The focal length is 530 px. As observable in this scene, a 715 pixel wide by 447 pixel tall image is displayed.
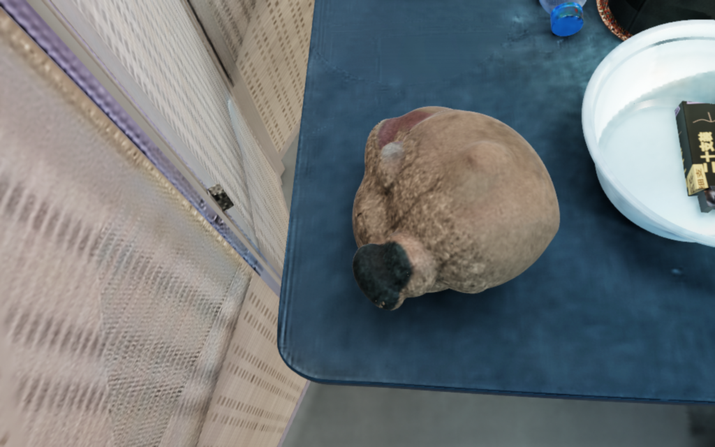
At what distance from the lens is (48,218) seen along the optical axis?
0.339 m

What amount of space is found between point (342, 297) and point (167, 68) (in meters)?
0.294

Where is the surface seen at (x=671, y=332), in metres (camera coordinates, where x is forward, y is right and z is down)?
(0.528, 0.313, 0.109)

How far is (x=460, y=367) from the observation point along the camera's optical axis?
0.532 meters

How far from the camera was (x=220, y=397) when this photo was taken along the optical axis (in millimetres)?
709

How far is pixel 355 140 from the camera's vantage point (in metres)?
0.648

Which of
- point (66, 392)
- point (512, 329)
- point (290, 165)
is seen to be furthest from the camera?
point (290, 165)

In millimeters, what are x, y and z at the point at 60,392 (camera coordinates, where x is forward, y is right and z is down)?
(408, -228, 130)

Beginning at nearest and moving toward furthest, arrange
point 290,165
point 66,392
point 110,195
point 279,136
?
1. point 110,195
2. point 66,392
3. point 279,136
4. point 290,165

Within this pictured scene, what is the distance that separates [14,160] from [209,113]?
40.2cm

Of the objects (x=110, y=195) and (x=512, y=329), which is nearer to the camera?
(x=110, y=195)

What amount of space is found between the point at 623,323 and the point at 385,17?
0.481 metres

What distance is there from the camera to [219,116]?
771 millimetres

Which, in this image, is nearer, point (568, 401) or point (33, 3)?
point (33, 3)

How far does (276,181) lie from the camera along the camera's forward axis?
1.400 m

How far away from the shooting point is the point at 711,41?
567 millimetres

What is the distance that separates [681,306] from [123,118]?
0.542 metres

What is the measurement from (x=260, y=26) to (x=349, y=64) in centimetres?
51.2

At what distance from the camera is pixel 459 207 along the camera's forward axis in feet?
1.342

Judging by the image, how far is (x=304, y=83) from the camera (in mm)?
1410

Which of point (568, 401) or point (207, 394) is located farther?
point (568, 401)

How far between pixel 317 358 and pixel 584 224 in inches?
12.72

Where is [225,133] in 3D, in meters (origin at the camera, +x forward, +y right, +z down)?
(0.765, -0.191, -0.131)
